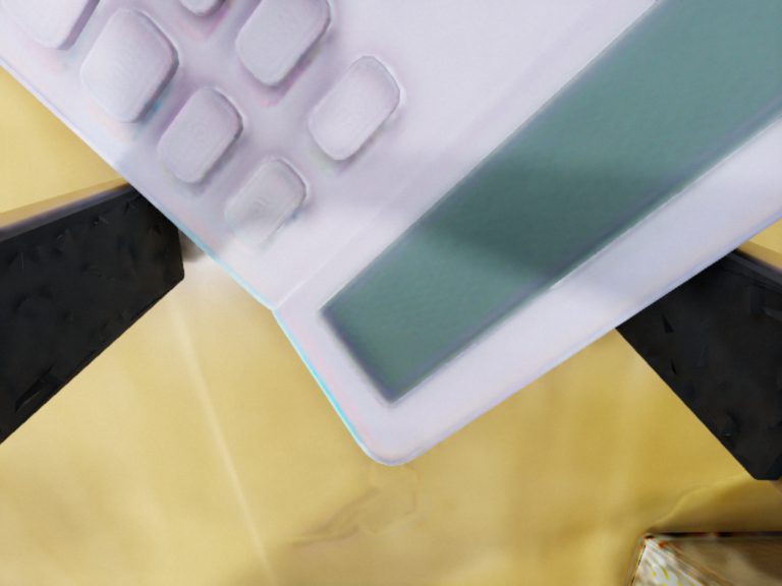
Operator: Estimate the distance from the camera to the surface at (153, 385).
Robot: 117 millimeters.
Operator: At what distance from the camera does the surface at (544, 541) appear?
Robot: 144 millimeters.
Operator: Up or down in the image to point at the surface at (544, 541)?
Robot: Down.
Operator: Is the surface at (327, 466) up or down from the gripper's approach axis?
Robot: Down.
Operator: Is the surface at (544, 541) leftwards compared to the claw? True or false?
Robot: False.
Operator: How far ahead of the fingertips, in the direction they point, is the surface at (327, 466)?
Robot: 6 millimeters.
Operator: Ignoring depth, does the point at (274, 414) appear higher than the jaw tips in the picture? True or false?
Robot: False.
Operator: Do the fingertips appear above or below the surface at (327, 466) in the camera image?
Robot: Above.
